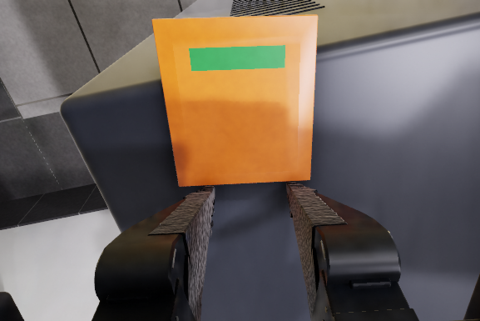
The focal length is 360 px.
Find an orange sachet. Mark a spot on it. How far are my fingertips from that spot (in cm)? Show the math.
Where the fingertips would meet: pixel (250, 184), depth ≈ 17.8 cm
Orange sachet: pixel (254, 86), depth ≈ 14.9 cm
Forward = object depth − fingertip depth = 14.9 − 17.8 = -2.9 cm
Right of the fingertips ≈ 0.3 cm
Down from the fingertips ≈ -4.2 cm
Distance = √(forward² + right² + down²) = √((-2.9)² + 0.3² + (-4.2)²) = 5.1 cm
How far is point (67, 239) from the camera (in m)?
1.03
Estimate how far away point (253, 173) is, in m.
0.17
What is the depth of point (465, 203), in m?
0.19
